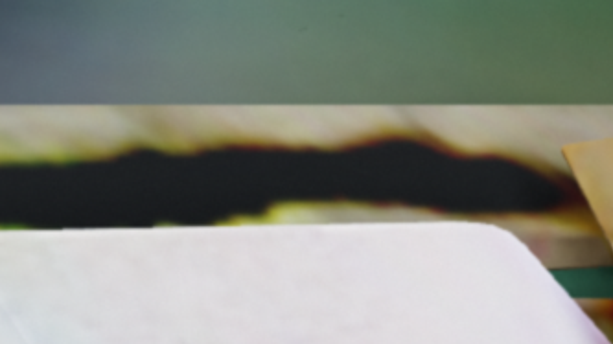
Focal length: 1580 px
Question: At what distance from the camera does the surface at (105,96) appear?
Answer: about 26.7 centimeters

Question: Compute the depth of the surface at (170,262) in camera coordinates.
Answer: about 20.0 centimeters

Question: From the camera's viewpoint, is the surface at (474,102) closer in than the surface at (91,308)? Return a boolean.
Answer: false

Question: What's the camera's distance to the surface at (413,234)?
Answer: about 21.8 centimeters

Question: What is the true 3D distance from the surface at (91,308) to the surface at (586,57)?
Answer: about 16.2 centimeters

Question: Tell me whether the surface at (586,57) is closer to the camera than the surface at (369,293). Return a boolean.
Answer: false

